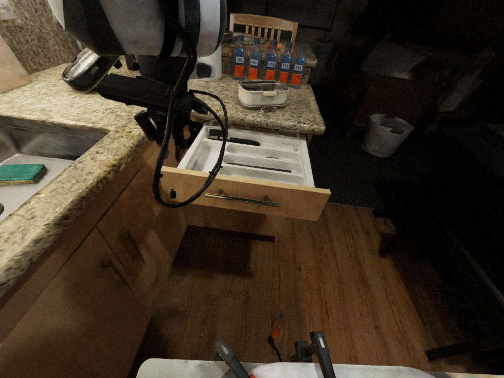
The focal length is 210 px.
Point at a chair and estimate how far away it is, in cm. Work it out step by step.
Position in the image: (251, 21)
Edges: (229, 21), (296, 31)
Size in pixels = √((296 − 229)² + (31 − 21)²) = 68 px
Physical size ≈ 45.8 cm
Depth = focal length × physical size / size in pixels = 210 × 45.8 / 68 = 141.4 cm
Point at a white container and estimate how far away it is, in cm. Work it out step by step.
Position in the image: (249, 92)
Edges: (238, 92), (287, 92)
Size in pixels = 287 − 238 = 49 px
Physical size ≈ 18.8 cm
Depth = focal length × physical size / size in pixels = 210 × 18.8 / 49 = 80.6 cm
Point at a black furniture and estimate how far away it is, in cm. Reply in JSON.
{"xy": [461, 241], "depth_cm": 90.2}
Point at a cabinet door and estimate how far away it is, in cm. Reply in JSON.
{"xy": [133, 230], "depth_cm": 66.7}
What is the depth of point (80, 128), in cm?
61.1
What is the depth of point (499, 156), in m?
0.930
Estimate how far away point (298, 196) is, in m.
0.572
